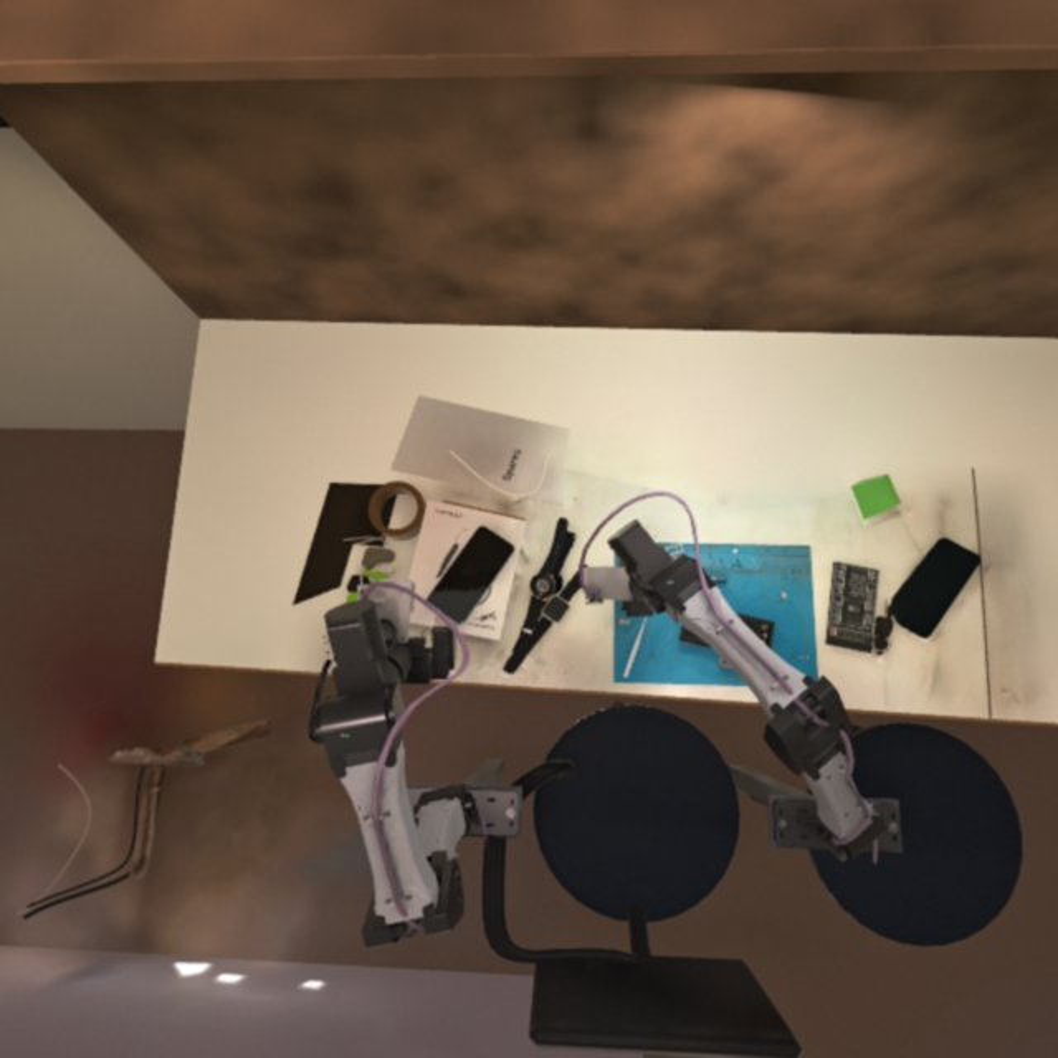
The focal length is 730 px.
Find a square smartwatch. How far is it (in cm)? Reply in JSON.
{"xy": [561, 607], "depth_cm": 127.8}
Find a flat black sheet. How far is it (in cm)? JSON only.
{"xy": [329, 559], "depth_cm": 132.5}
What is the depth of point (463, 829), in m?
1.066
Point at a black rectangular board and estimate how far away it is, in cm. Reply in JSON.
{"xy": [852, 614], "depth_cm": 125.7}
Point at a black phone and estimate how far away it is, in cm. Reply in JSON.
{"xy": [921, 589], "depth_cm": 125.6}
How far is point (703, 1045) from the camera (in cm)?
100.5
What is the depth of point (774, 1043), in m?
1.006
